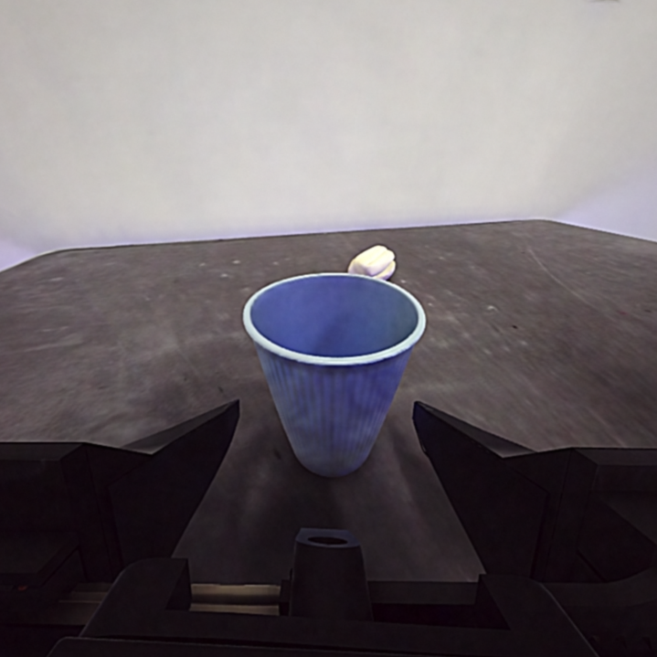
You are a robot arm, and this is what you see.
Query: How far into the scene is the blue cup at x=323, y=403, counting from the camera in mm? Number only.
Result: 103
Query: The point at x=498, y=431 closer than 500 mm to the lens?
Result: yes
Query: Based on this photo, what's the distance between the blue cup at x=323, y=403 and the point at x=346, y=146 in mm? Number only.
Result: 687
